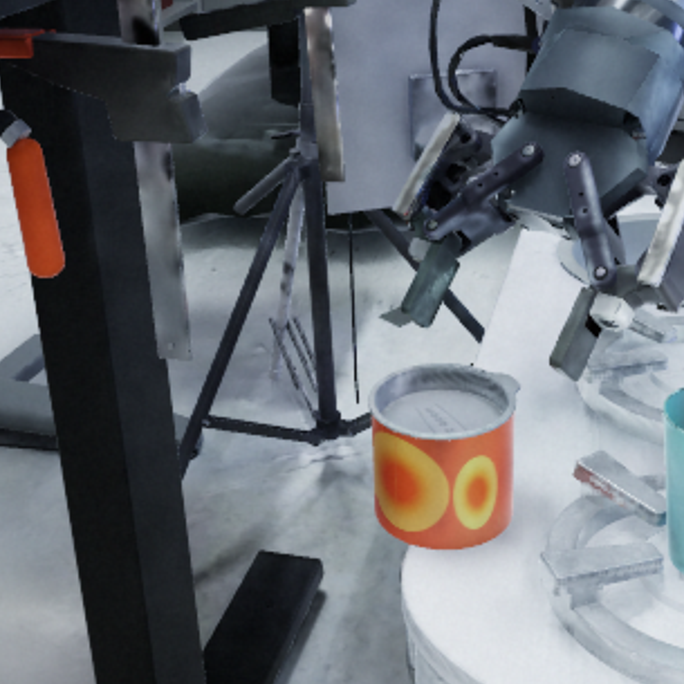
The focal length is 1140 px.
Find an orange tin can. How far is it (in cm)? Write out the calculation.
Location: (429, 505)
Edges: (374, 485), (513, 478)
Span in the image = sqrt((513 - 374)^2 + (485 - 478)^2) = 139 px
Actual span ≈ 6.1 cm
Depth = focal length * actual span / span in the image = 1140 * 6.1 / 139 = 50.0 cm
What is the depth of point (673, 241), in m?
0.480
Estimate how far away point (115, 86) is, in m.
0.532
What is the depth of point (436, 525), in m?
0.493
